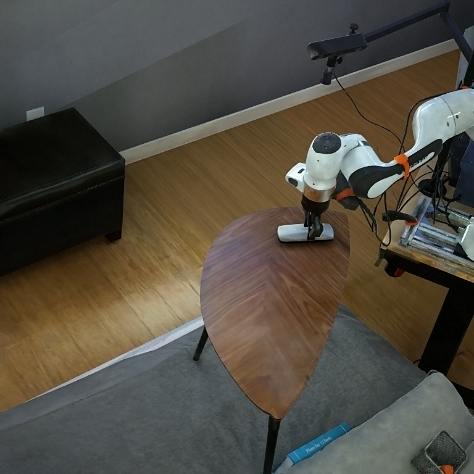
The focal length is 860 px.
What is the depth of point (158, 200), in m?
3.990
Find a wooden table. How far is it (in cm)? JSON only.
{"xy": [261, 287], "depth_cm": 228.1}
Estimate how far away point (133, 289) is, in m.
3.560
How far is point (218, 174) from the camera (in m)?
4.179
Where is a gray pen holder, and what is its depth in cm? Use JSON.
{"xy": [421, 460], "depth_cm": 221.3}
